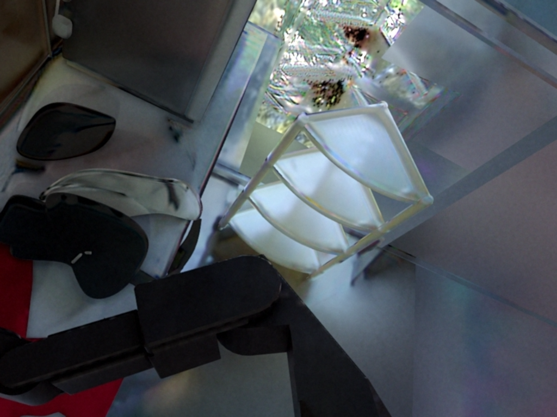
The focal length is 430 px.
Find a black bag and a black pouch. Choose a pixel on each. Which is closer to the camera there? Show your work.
Black bag: at (114, 239), depth ≈ 79.1 cm
Black pouch: at (74, 134), depth ≈ 87.2 cm
Compare the depths: 79.1 < 87.2
Closer to the camera: black bag
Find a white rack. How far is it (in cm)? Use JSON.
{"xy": [390, 170], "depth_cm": 134.3}
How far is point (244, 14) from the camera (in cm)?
79.2
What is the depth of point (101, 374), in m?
0.488
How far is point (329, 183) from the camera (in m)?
1.514
